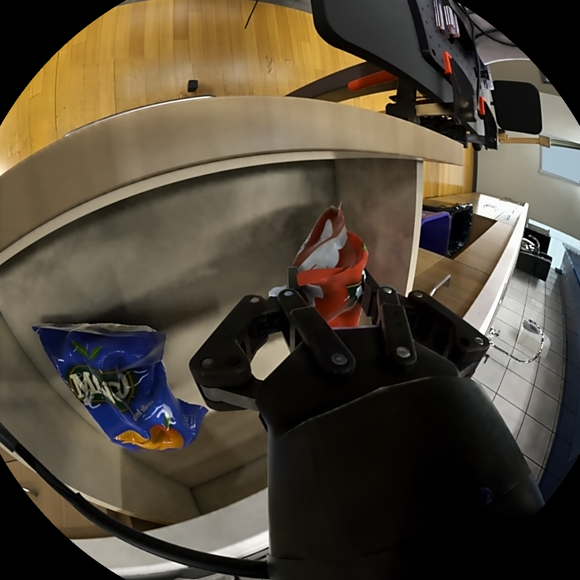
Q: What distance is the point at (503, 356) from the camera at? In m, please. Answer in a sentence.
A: The point at (503, 356) sits 0.822 m from the camera.
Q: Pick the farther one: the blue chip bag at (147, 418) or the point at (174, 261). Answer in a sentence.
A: Of the blue chip bag at (147, 418) and the point at (174, 261), the more distant from the viewpoint is the point at (174, 261).
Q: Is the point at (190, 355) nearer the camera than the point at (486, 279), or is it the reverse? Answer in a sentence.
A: Checking the point at (190, 355) against the point at (486, 279), the one with less depth is the point at (190, 355).
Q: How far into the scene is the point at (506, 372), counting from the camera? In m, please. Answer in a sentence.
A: From the viewpoint of this photo, the point at (506, 372) is 0.738 m away.
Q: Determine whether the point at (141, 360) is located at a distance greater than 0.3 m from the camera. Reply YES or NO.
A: NO
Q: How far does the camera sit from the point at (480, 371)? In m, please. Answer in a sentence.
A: The distance between the camera and the point at (480, 371) comes out to 0.799 m.
